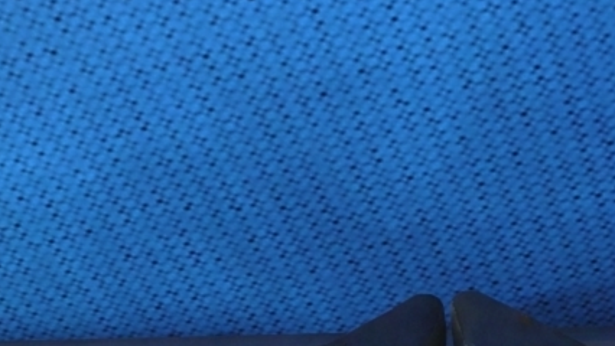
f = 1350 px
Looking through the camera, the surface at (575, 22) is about 0.192m away.
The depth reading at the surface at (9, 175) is 0.217m.
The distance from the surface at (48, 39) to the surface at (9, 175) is 0.028m.
